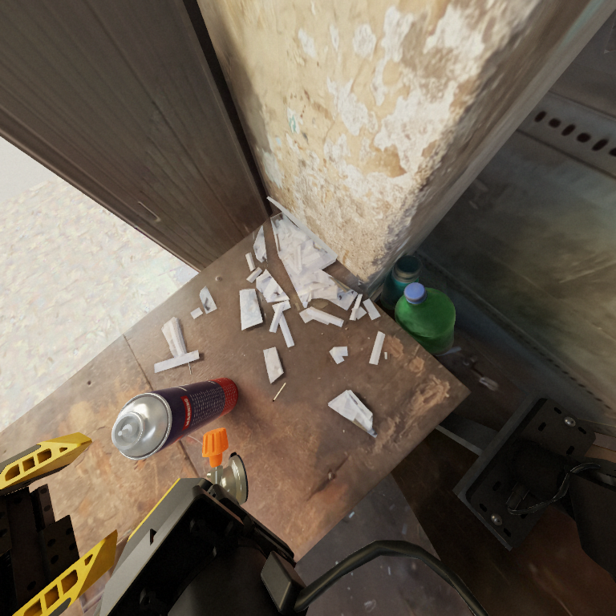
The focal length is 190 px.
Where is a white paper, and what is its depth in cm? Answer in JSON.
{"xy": [252, 313], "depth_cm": 37.7}
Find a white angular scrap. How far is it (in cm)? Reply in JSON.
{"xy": [358, 413], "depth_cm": 31.5}
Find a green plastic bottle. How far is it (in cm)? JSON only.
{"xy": [431, 316], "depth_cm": 30.9}
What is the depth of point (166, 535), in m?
0.083
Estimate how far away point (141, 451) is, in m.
0.186
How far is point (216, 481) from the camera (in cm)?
16.5
